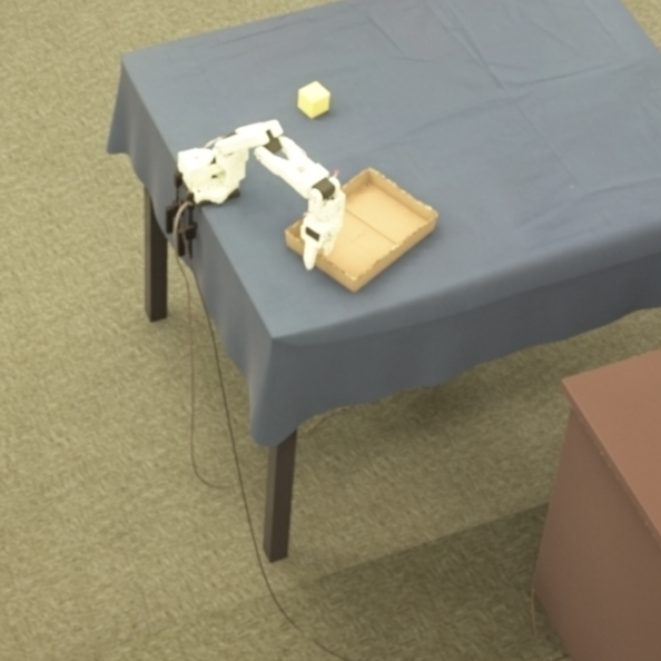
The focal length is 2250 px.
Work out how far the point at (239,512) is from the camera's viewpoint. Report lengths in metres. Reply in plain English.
Close to 4.55 m.
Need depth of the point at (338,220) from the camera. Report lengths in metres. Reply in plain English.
Approximately 3.92 m.
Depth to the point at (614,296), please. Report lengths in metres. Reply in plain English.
It's 4.19 m away.
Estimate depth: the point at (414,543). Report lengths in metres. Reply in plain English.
Its depth is about 4.52 m.
